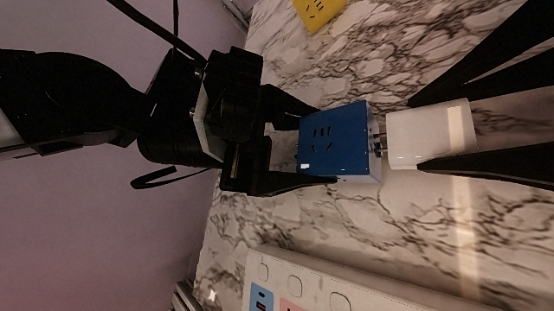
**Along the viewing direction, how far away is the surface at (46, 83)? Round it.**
Approximately 10 cm.

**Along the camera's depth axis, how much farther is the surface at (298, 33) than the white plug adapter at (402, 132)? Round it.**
The surface at (298, 33) sits 18 cm further back.

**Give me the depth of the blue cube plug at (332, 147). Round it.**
It's roughly 13 cm from the lens.

